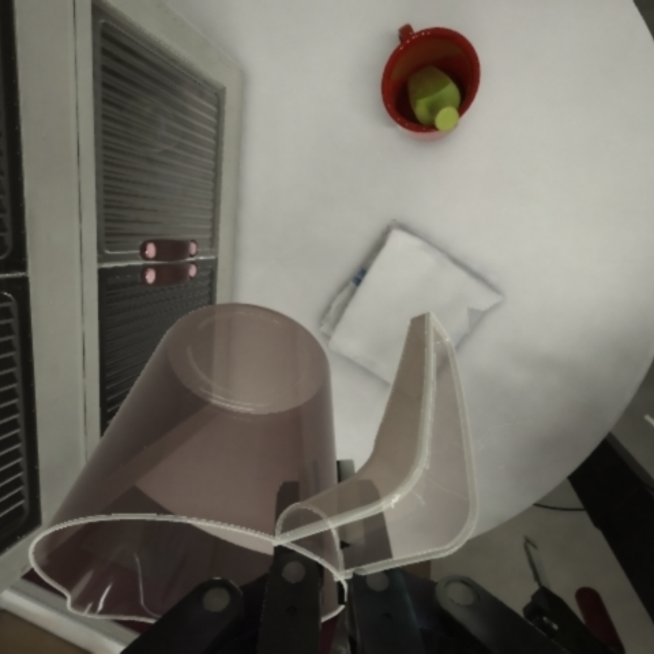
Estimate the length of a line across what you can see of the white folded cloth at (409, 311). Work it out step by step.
Physical size ≈ 17.6 cm
Edge pixels: (369, 369), (452, 249)
Apparent size = √((452 - 369)² + (369 - 249)²) = 146 px
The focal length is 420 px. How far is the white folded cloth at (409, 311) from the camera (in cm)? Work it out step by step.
Distance from the camera = focal length × physical size / apparent size = 420 × 17.6 / 146 = 50.6 cm
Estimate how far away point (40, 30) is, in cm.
26.8
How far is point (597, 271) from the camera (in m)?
0.47
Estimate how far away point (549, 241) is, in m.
0.48
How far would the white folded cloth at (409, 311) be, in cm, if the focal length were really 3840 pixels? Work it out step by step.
Distance from the camera = focal length × physical size / apparent size = 3840 × 17.6 / 146 = 462.9 cm
